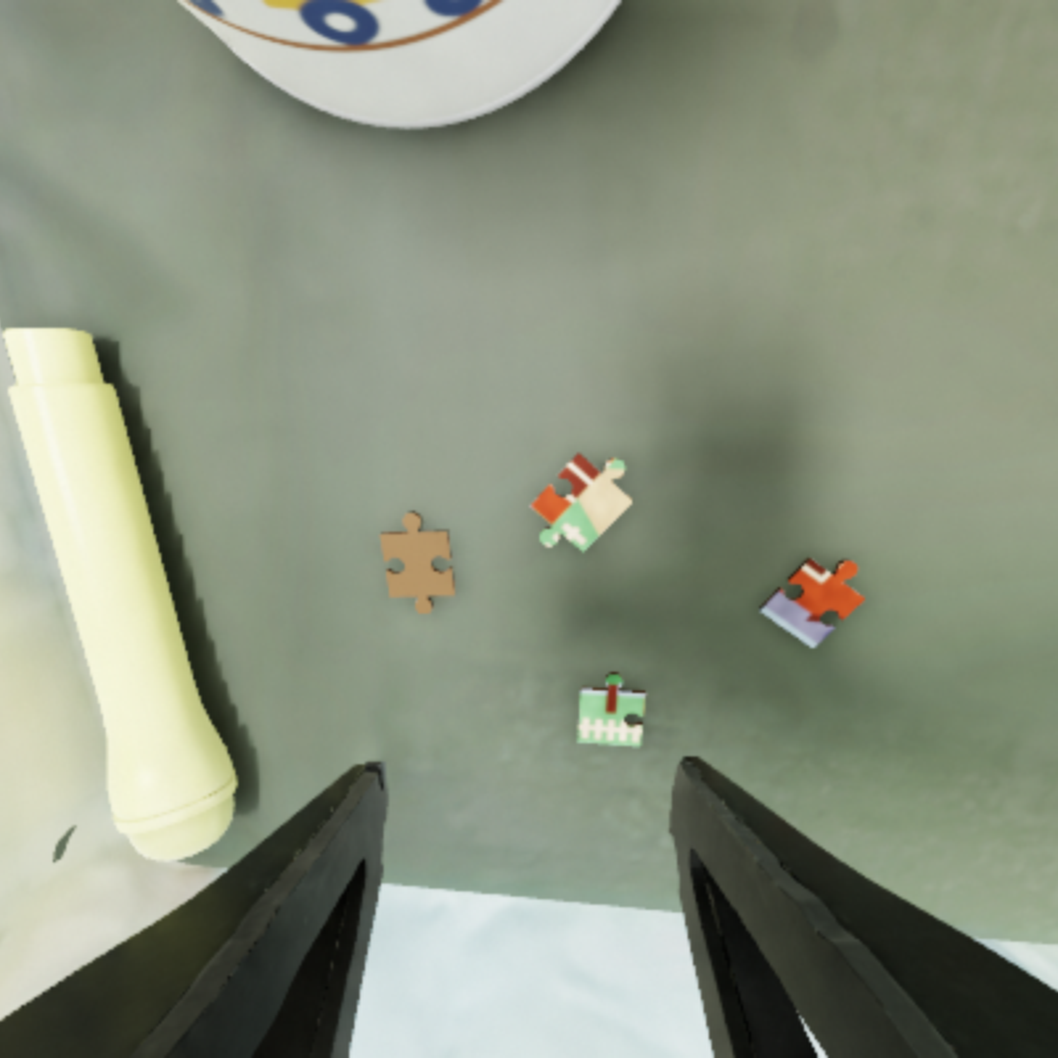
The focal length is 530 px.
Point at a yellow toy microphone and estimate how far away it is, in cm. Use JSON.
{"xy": [186, 808], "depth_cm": 24.2}
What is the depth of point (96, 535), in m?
0.210
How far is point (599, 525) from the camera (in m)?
0.220
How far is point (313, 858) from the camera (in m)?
0.060
